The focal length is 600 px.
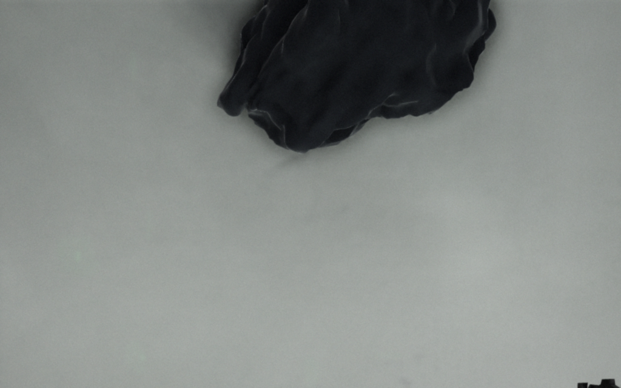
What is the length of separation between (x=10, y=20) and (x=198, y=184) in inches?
2.30

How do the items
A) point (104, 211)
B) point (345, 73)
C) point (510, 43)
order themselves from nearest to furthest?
point (345, 73), point (510, 43), point (104, 211)

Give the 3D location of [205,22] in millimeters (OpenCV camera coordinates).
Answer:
(-24, -40, 140)

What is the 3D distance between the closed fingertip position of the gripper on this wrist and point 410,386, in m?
0.090

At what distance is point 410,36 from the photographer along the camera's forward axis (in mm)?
115

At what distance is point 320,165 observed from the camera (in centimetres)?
15.2

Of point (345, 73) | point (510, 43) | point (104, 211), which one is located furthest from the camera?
point (104, 211)

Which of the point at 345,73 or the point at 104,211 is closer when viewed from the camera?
the point at 345,73

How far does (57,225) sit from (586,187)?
13.9cm

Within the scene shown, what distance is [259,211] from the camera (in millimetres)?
159

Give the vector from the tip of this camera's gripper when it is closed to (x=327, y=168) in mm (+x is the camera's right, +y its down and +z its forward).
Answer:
(7, -47, 55)

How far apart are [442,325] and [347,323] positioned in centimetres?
2.7

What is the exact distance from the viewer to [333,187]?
0.155 meters

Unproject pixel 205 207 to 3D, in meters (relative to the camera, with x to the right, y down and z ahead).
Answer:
(-0.028, 0.004, 0.159)

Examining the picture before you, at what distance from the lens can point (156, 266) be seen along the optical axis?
0.548ft

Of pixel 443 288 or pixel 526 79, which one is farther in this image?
pixel 443 288

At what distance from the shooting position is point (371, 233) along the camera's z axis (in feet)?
0.523

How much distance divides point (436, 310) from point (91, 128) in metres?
0.104

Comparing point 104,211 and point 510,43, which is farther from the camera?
point 104,211

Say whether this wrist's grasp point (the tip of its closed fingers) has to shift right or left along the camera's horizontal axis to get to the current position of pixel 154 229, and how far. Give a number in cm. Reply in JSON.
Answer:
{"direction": "left", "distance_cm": 4.0}

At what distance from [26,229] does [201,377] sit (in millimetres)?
66

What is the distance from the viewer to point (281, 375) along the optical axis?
180mm

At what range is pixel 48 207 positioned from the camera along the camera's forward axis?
6.34 inches

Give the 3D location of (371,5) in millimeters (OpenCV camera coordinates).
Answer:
(11, -34, 110)

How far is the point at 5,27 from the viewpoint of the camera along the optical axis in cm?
14.2

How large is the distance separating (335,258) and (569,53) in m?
0.077
